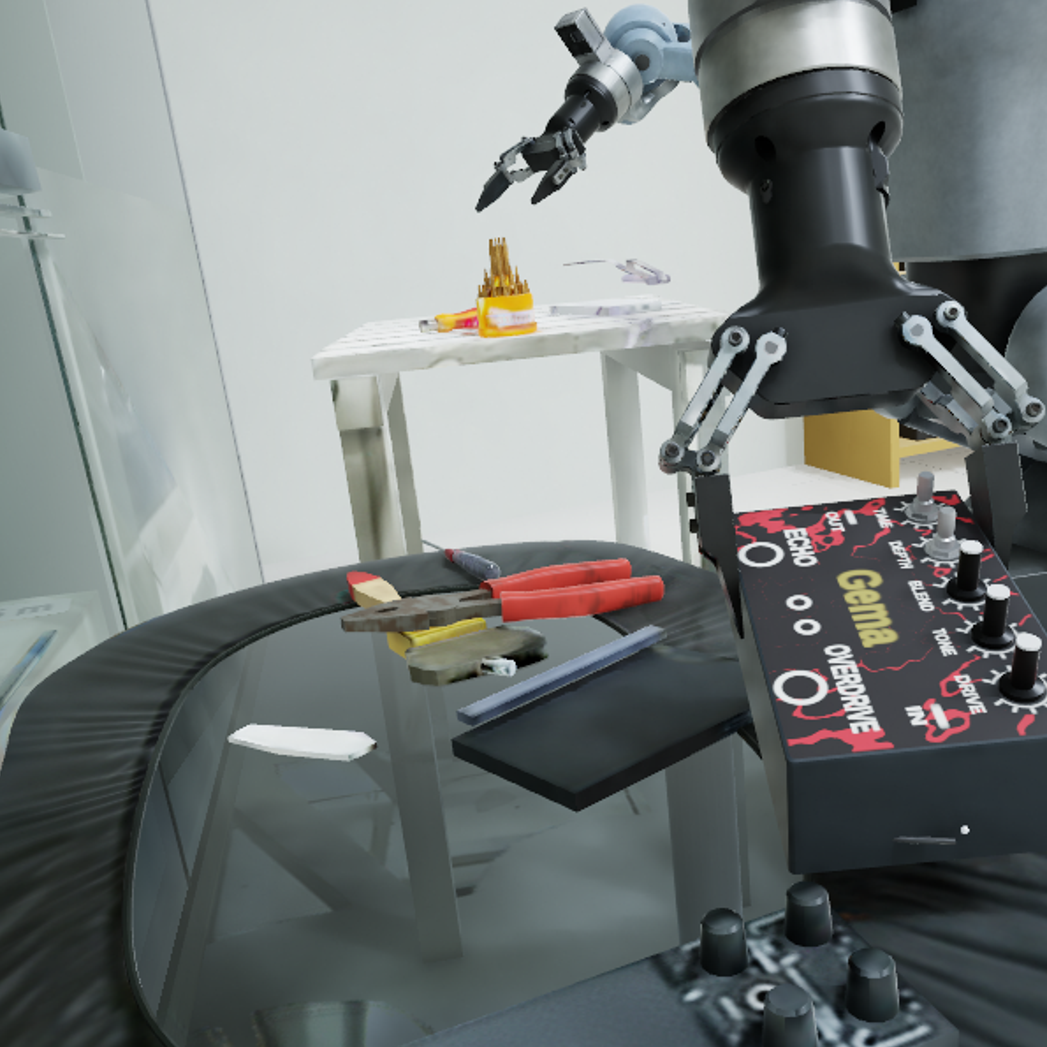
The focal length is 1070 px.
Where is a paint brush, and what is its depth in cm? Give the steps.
Position in the image: (428, 660)
Endpoints: (406, 660), (545, 638)
Apparent size = √((545 - 406)² + (660 - 638)²) = 141 px
Real size ≈ 7.7 cm
Depth = focal length × real size / apparent size = 1070 × 7.7 / 141 = 58.4 cm
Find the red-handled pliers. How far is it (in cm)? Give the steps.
Position in the image: (555, 599)
Endpoints: (341, 616), (661, 580)
Apparent size = √((661 - 341)² + (616 - 580)²) = 322 px
Real size ≈ 19.2 cm
Depth = focal length × real size / apparent size = 1070 × 19.2 / 322 = 63.8 cm
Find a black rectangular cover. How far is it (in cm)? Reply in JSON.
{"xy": [609, 717], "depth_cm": 49.0}
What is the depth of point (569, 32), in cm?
123.7
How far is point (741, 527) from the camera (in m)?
0.413
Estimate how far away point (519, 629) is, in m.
0.615
